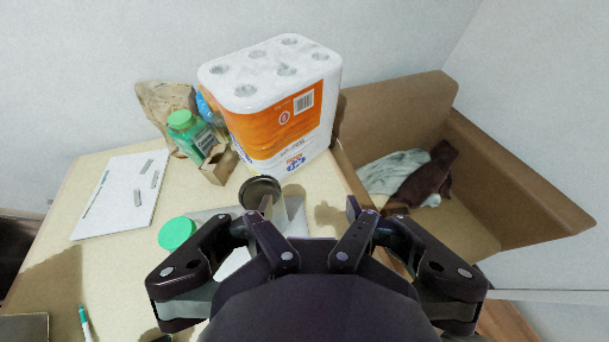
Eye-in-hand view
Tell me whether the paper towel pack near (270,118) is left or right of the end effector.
left
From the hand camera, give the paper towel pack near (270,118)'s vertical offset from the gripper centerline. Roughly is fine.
up by 0.09 m
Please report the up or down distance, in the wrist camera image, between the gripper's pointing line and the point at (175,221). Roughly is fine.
down by 0.09 m
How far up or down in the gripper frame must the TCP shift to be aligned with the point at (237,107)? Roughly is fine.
up by 0.11 m
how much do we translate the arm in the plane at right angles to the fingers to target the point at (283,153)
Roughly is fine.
left by 0.06 m, up by 0.00 m
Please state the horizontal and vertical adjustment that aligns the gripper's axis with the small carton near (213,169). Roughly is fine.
left by 0.27 m, down by 0.04 m
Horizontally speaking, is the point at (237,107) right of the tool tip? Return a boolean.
false
